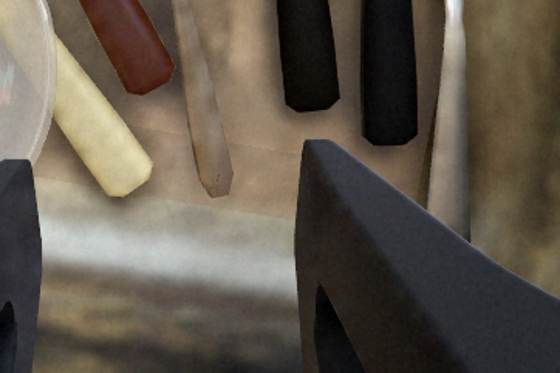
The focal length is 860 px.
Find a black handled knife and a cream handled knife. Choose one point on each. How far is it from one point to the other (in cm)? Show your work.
Black handled knife: at (302, 37), depth ~ 26.1 cm
Cream handled knife: at (81, 124), depth ~ 26.3 cm
Offset in the image plane ~ 7.2 cm
Depth offset = 26.3 - 26.1 = 0.2 cm
Distance = sqrt(offset in the image plane**2 + depth offset**2) = sqrt(7.2**2 + 0.2**2) = 7.2 cm
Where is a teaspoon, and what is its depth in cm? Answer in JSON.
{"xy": [195, 107], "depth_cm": 27.1}
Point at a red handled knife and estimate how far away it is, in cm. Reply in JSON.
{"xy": [127, 45], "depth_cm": 26.0}
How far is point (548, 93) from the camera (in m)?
0.26
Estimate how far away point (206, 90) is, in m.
0.27
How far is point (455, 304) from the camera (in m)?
0.05
